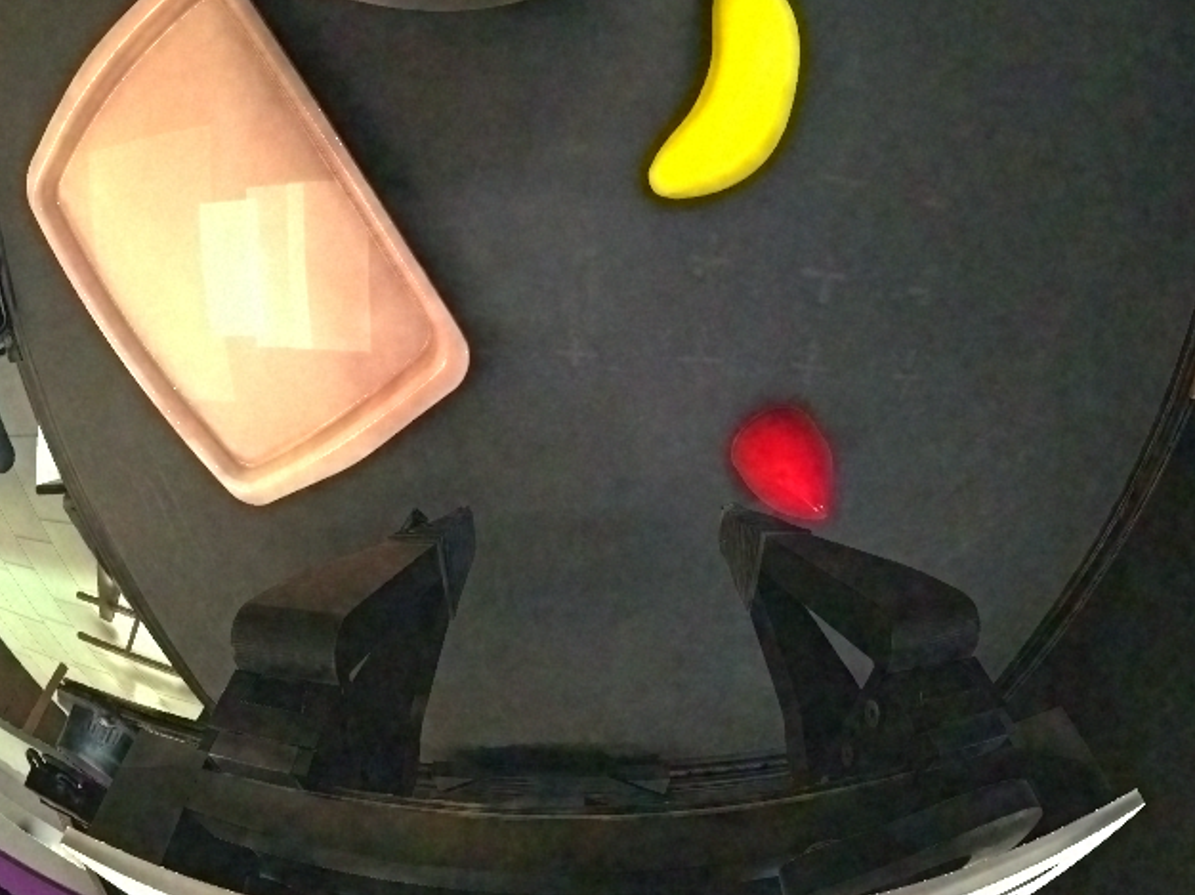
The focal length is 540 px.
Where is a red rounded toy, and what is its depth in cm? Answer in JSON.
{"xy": [779, 460], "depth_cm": 20.0}
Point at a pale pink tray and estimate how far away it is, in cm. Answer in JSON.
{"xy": [132, 195], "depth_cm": 15.0}
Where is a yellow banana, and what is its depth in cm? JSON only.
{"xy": [747, 107], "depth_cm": 13.0}
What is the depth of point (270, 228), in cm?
16.8
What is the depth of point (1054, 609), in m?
0.325
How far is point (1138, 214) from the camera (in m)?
0.159
